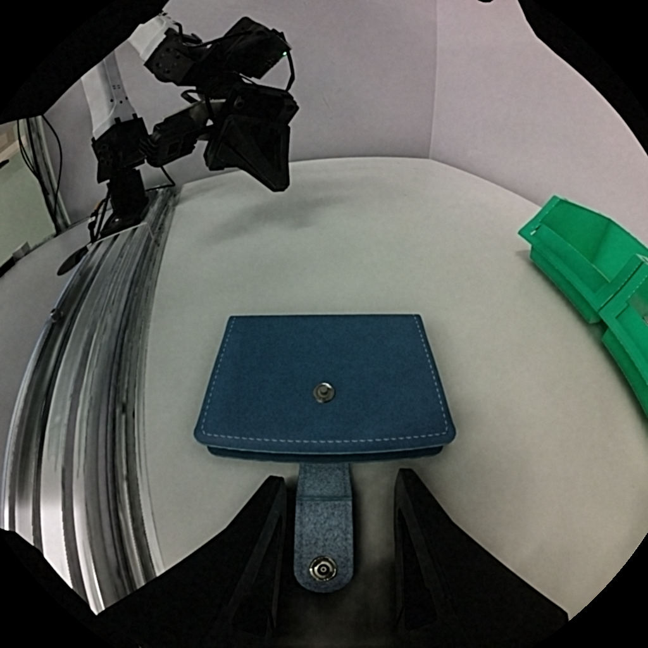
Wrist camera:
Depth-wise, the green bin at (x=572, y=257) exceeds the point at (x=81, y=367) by 3.2cm.
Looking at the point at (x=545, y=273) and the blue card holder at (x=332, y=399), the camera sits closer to the blue card holder at (x=332, y=399).
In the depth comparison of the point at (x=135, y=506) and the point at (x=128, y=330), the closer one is the point at (x=135, y=506).
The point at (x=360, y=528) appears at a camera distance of 8.0cm.
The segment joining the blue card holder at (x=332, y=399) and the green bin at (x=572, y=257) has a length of 23.9cm.
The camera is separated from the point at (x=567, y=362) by 12.9cm.
